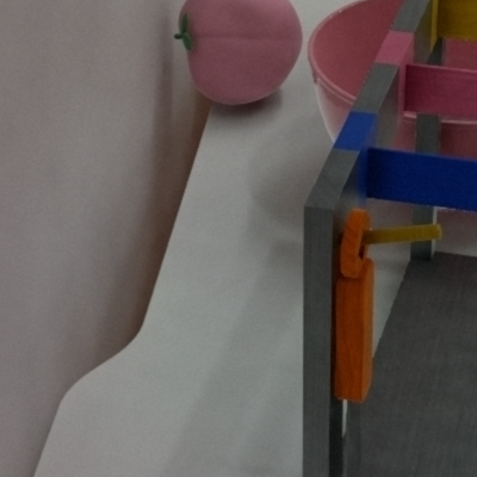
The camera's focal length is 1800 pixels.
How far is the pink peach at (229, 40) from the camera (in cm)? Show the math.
Actual span ≈ 6.4 cm
Endpoints: (187, 58), (296, 12)
Apparent span = √((296 - 187)² + (58 - 12)²) = 118 px
Distance from the camera = focal length × actual span / apparent span = 1800 × 6.4 / 118 = 97.6 cm
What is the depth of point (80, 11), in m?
0.756
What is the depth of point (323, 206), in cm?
58.7
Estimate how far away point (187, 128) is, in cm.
106.3
